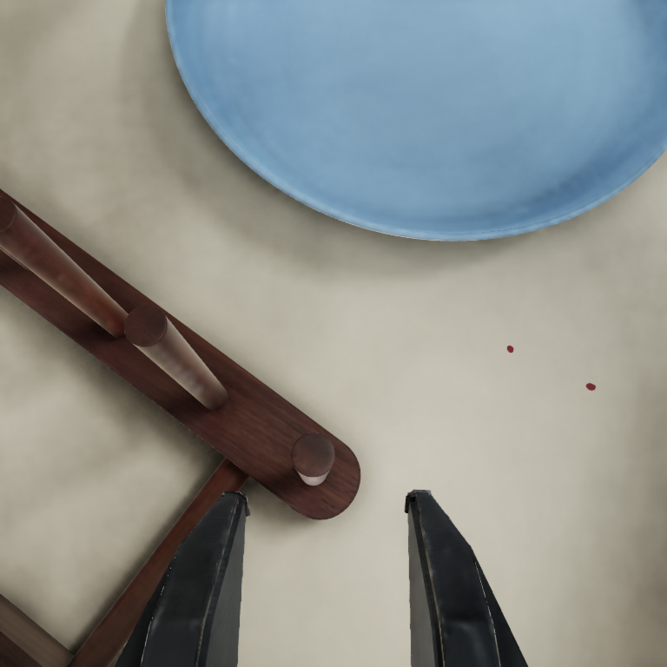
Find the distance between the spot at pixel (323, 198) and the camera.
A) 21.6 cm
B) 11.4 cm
A
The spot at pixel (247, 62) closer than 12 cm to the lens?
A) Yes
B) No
B
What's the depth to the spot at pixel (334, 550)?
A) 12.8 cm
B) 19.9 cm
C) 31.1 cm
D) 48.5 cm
B
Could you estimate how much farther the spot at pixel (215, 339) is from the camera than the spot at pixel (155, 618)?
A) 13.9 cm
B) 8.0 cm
A
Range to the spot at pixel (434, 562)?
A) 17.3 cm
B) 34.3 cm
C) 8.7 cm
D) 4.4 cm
C
